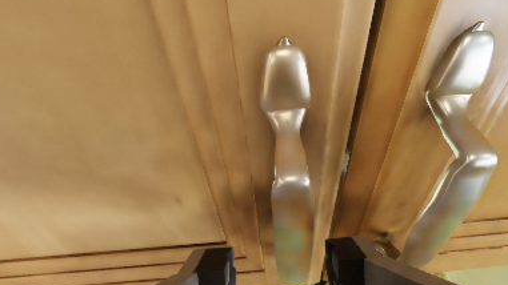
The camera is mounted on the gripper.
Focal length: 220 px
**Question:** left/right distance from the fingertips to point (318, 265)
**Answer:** 2.6 cm right

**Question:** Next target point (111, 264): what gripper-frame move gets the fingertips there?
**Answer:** 9.5 cm left / 2.5 cm down / 3.9 cm forward

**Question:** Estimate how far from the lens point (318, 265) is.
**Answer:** 14.1 cm

